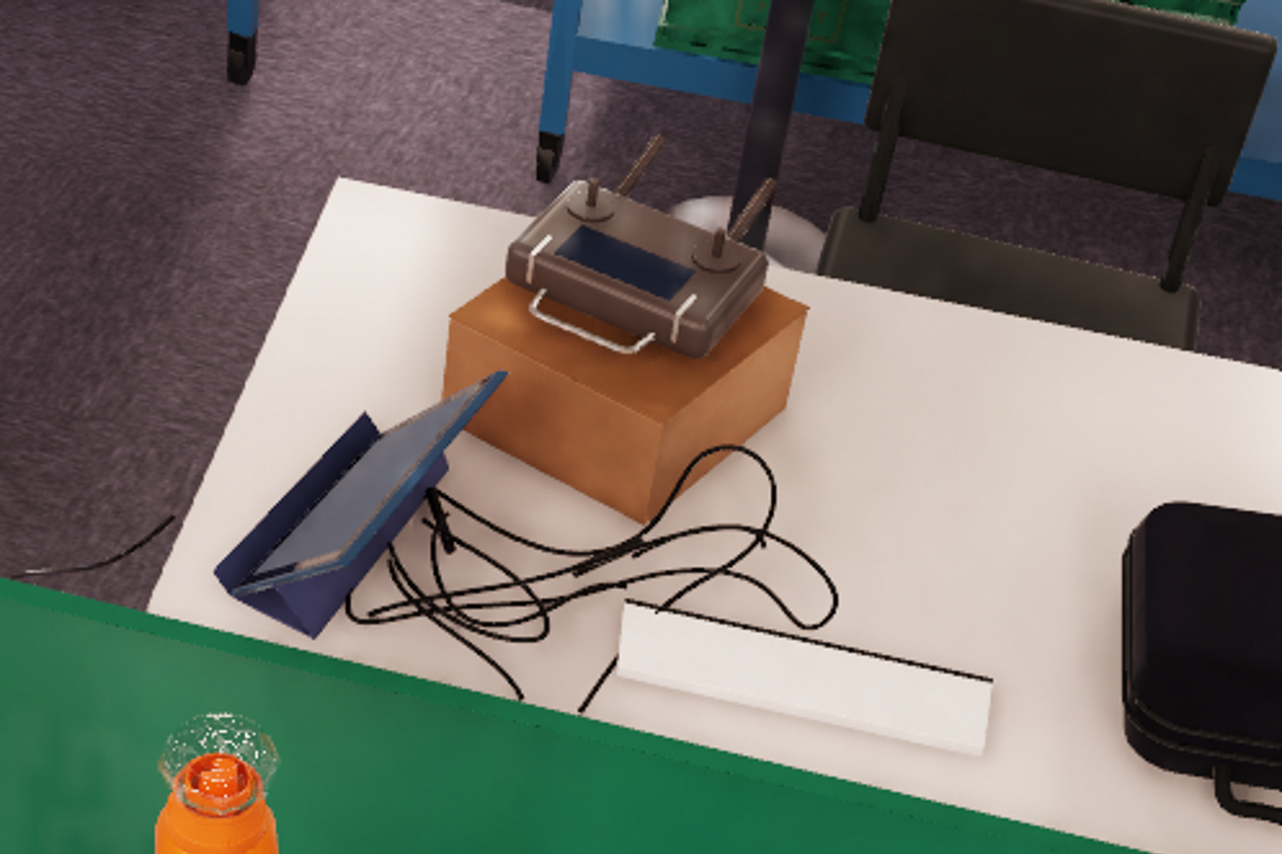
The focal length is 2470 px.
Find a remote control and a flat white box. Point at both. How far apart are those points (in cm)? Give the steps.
Remote control: at (692, 269), depth ≈ 197.7 cm
Flat white box: at (849, 672), depth ≈ 185.5 cm
Offset in the image plane ≈ 33.2 cm
Depth offset = 197.7 − 185.5 = 12.2 cm
Total distance = √(offset in the image plane² + depth offset²) = √(33.2² + 12.2²) = 35.4 cm
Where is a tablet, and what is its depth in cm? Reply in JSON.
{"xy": [377, 494], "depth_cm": 179.7}
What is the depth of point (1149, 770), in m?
1.823
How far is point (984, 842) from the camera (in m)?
1.738
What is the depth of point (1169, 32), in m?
2.574
